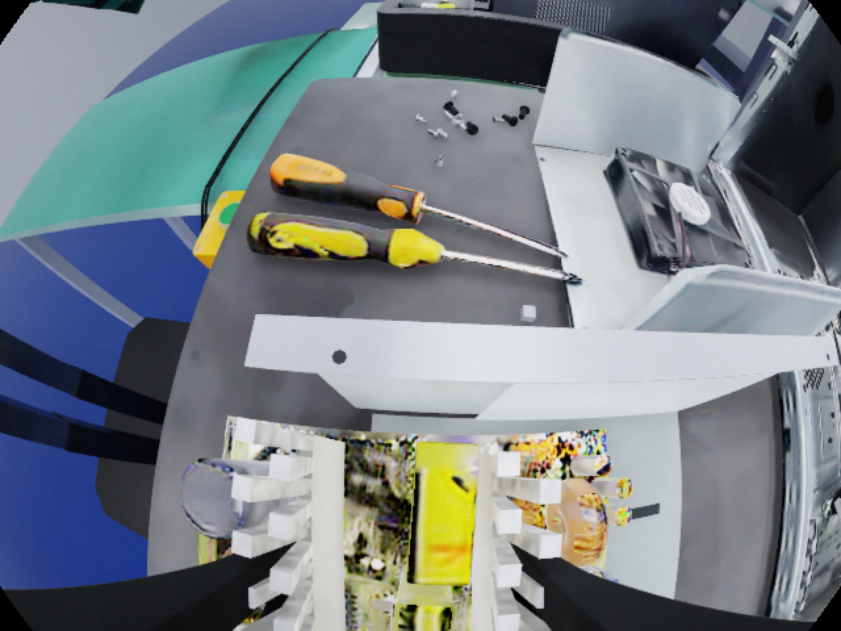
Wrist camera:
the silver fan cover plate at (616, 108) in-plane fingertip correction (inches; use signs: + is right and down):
[+4.9, -7.1]
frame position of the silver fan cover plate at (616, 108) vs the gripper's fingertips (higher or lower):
higher
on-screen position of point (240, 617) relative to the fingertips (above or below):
below
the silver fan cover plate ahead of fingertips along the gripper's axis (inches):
3.9
